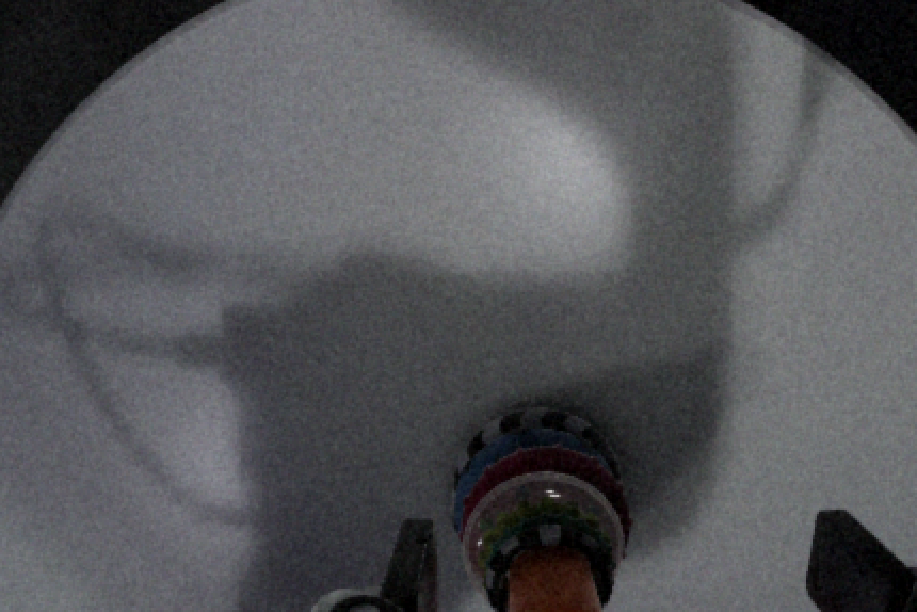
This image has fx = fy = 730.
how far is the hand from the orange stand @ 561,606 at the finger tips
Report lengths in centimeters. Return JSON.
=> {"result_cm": 12}
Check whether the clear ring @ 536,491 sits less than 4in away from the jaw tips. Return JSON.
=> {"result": false}
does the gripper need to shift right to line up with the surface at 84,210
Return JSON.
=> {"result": false}
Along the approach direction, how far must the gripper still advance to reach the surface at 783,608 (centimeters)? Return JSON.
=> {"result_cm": 27}
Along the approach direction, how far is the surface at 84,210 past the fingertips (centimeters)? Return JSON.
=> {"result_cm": 28}
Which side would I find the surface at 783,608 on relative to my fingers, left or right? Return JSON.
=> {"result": "right"}
